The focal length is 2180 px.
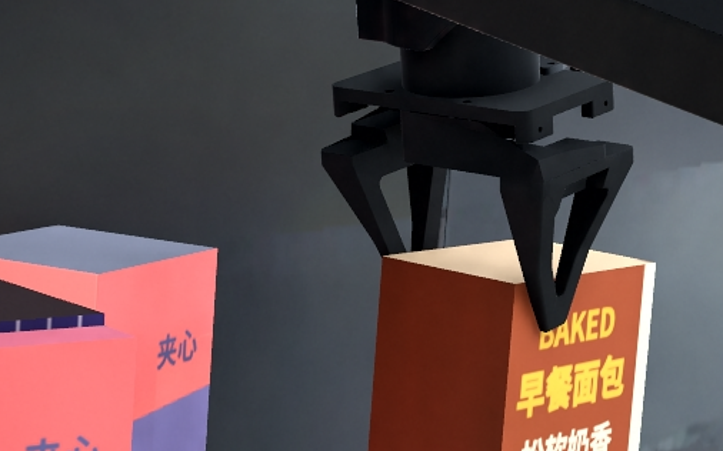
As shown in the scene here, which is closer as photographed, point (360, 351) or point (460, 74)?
point (460, 74)

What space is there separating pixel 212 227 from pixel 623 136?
31.5cm

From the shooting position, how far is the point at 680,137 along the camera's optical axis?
1.35 meters

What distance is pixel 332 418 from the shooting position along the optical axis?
3.887 ft

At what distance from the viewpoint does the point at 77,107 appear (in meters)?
1.04

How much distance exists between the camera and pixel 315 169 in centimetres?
114.9

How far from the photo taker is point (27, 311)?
2.632 feet

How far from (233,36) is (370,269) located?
0.539 feet

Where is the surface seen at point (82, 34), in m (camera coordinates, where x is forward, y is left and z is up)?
(1.036, 0.133, 0.091)

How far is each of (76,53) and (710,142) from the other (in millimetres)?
488

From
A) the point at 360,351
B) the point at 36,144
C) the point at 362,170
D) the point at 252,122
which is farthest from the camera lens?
the point at 360,351

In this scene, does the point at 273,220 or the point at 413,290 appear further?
the point at 273,220

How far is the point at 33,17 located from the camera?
3.335 ft

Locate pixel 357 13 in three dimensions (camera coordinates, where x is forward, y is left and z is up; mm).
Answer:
(888, 1, 87)

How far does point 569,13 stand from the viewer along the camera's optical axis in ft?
1.78

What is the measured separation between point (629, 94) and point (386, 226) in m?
0.42

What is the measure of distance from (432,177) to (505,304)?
86 millimetres

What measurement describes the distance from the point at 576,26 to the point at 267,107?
58.6 cm

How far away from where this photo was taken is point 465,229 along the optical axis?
123.2 centimetres

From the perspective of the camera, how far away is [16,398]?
743 millimetres

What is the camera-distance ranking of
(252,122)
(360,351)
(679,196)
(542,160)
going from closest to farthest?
1. (542,160)
2. (252,122)
3. (360,351)
4. (679,196)

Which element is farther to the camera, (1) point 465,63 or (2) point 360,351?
(2) point 360,351

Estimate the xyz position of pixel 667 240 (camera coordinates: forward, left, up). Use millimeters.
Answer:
(1355, -190, -9)
